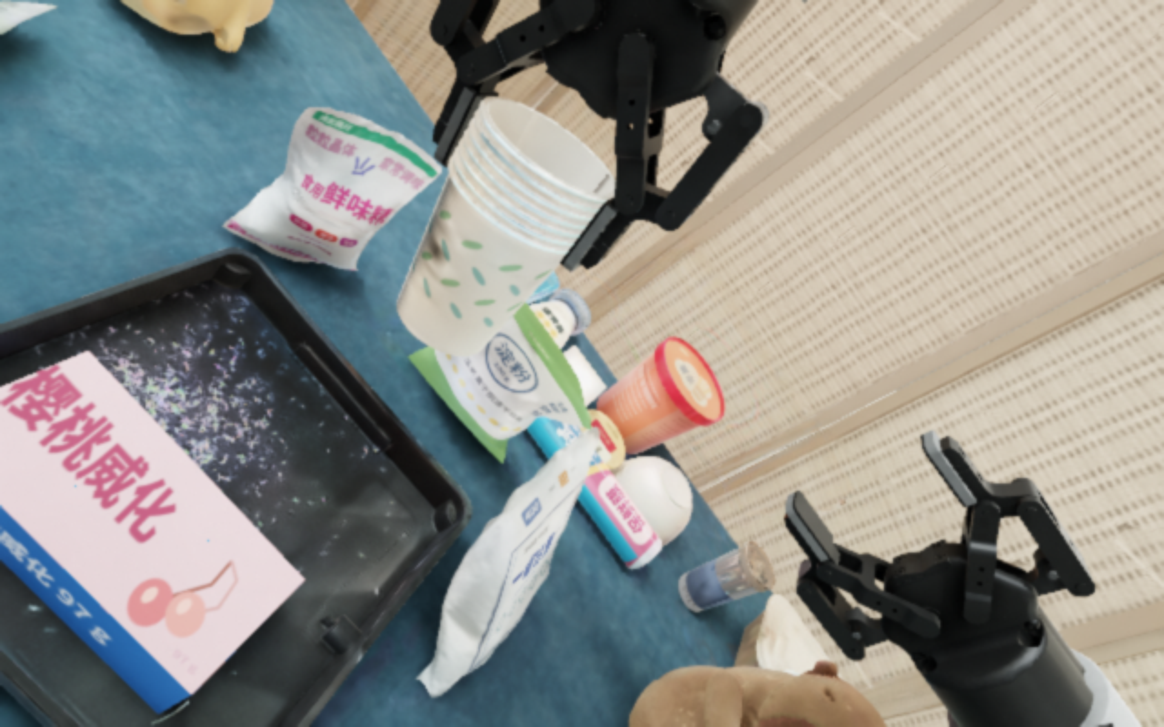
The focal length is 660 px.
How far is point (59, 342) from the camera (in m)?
0.407
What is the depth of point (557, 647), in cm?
57.9
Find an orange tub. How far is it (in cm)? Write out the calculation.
Location: (639, 388)
Edge pixels: (623, 378), (663, 441)
Apparent size = √((663 - 623)² + (441 - 378)²) = 75 px
Physical size ≈ 8.9 cm
Depth = focal length · physical size / apparent size = 660 · 8.9 / 75 = 78.3 cm
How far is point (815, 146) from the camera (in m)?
1.275
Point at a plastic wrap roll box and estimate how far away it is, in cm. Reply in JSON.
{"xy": [597, 502], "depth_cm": 67.4}
